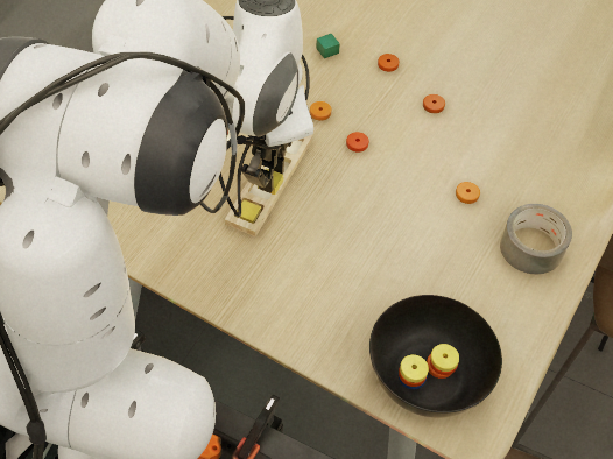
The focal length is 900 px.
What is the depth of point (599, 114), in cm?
151.1
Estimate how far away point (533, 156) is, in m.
1.46
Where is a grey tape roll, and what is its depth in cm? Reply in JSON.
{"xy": [538, 212], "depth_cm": 133.9}
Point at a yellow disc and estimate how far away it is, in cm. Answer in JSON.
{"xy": [449, 367], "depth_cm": 119.2}
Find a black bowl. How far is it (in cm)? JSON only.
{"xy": [417, 331], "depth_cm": 125.4}
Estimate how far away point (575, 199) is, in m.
1.40
